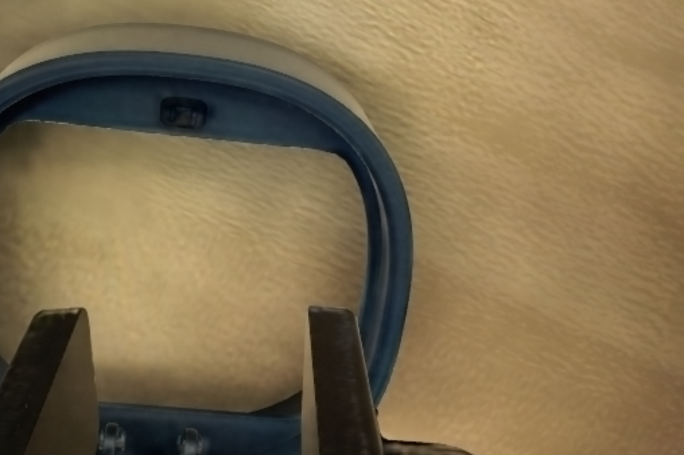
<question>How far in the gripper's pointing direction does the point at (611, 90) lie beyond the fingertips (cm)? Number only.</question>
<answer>15.4</answer>
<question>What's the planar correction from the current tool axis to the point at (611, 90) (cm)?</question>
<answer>right: 11.6, up: 0.3</answer>
